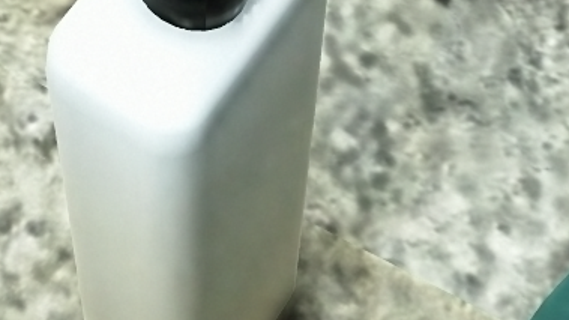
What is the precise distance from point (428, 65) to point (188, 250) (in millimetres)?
194

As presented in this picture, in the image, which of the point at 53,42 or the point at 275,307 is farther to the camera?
the point at 275,307

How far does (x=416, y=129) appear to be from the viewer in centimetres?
53.6

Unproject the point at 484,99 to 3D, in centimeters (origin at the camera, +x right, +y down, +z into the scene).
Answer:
(6.6, -2.0, 54.2)

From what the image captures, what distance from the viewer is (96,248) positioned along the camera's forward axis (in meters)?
0.396

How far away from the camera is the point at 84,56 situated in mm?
334

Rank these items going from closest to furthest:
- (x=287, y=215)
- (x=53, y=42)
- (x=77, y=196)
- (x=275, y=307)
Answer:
(x=53, y=42), (x=77, y=196), (x=287, y=215), (x=275, y=307)

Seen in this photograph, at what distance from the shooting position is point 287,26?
1.155 ft

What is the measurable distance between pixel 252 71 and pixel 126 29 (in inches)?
1.11

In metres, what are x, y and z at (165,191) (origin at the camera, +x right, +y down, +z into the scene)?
(-0.025, 0.007, 0.350)

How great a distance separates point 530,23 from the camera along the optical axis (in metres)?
0.558

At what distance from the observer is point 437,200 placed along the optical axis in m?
0.523

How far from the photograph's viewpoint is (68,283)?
50.4cm

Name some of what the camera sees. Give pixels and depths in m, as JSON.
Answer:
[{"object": "soap bottle", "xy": [165, 275], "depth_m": 0.386}]

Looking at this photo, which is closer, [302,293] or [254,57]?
[254,57]

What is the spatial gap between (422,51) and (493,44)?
0.95 inches

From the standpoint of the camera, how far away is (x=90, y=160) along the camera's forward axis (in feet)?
1.170

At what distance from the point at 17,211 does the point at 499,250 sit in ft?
0.497
